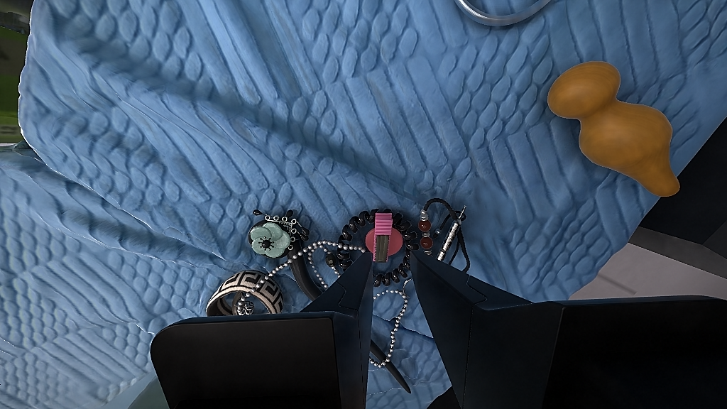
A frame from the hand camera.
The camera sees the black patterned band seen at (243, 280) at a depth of 13.9 centimeters.
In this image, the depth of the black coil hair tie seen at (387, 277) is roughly 14.1 centimeters.
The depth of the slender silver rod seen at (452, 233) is 13.1 centimeters.
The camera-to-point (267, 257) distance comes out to 13.7 centimeters.
